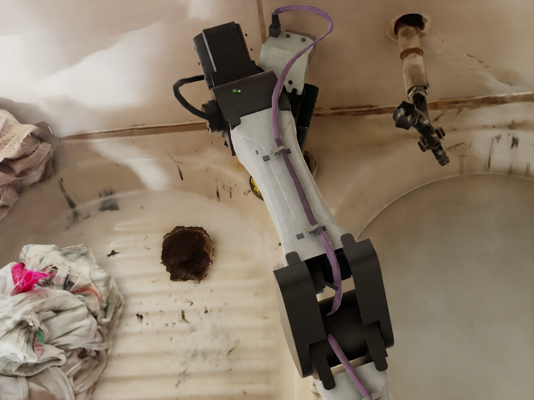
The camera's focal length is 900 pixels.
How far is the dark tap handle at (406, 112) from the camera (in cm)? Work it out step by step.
Actual span: about 3.0 cm
Opposite edges: (402, 128), (409, 102)
Span in pixels = sqrt((409 - 402)^2 + (128 - 102)^2) = 27 px
Depth = focal length * actual span / span in pixels = 900 * 3.0 / 27 = 100.0 cm
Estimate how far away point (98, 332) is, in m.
1.141
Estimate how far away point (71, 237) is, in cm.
130.3
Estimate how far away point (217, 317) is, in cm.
118.2
